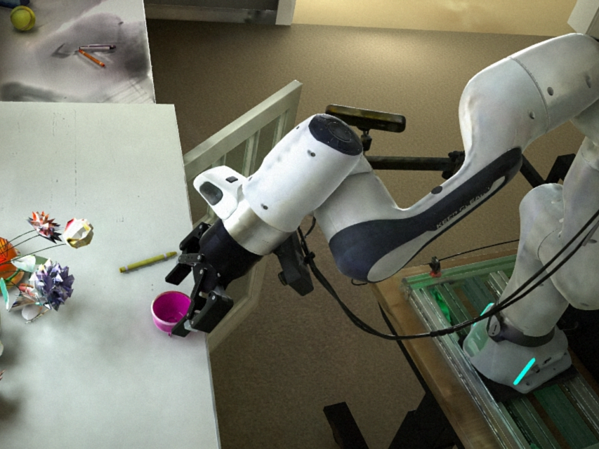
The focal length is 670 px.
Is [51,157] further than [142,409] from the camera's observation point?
Yes

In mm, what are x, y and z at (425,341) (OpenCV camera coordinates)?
(276, 255, 1468)

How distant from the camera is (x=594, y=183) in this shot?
3.350ft

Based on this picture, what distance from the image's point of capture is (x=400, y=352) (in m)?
2.341

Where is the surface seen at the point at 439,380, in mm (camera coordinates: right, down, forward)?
(291, 325, 1401)

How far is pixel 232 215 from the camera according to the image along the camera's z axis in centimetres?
80.3

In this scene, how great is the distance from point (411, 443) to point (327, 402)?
59.0 cm

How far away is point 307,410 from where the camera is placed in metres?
2.114

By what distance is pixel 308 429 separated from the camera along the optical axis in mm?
2067

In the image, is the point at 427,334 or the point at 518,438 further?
the point at 518,438

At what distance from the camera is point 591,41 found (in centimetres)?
82.5

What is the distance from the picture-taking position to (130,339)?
2.995 feet

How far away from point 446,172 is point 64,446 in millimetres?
1059

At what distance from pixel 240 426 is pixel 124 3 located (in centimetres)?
132.1

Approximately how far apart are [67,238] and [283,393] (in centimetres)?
142.3

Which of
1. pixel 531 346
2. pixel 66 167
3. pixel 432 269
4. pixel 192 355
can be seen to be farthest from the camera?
pixel 432 269

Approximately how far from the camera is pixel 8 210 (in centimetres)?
104.6
